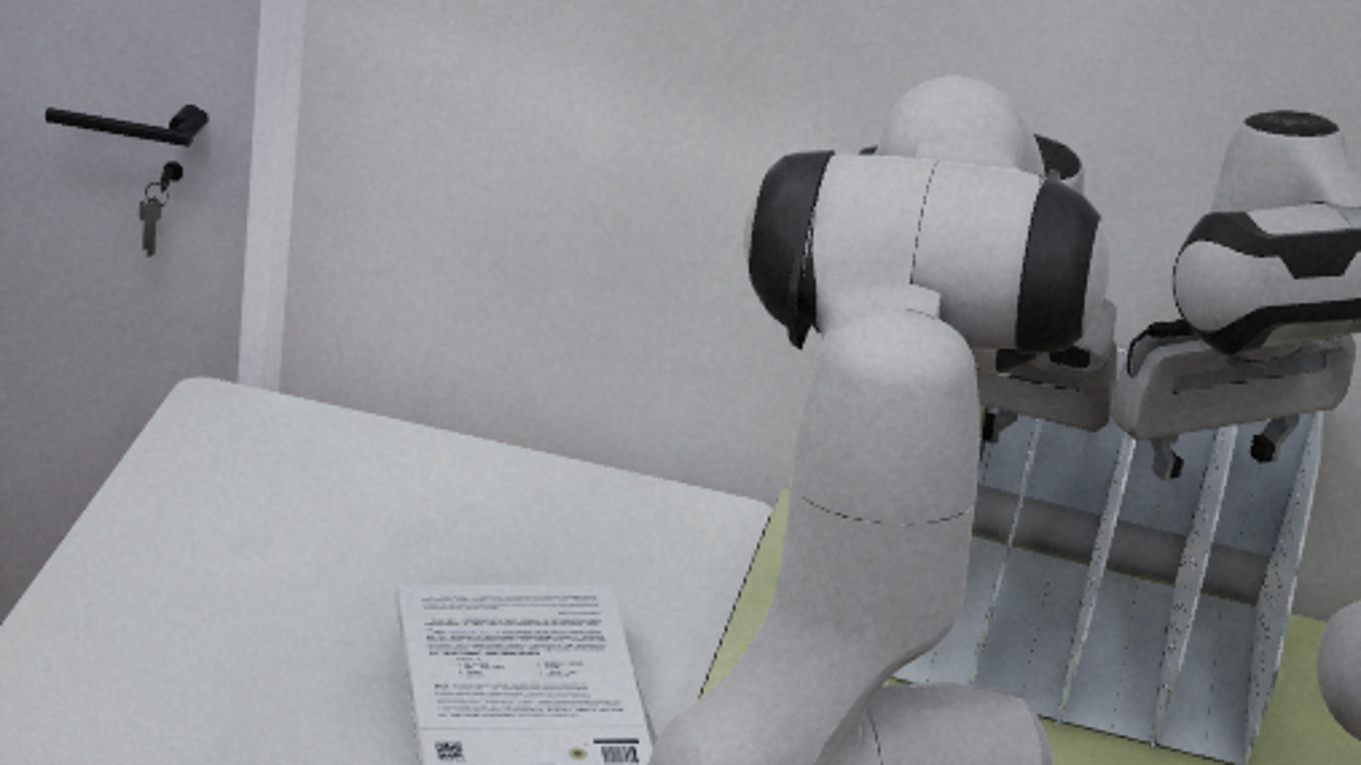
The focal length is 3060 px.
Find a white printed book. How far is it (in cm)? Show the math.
Position in the image: (524, 723)
Edge pixels: (408, 691), (636, 688)
Apparent size = √((636 − 408)² + (691 − 688)²) = 228 px
Real size ≈ 18.7 cm
Depth = focal length × real size ÷ apparent size = 3060 × 18.7 ÷ 228 = 251.0 cm
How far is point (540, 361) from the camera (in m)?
2.874
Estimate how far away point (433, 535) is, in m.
2.757
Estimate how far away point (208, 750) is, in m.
2.453
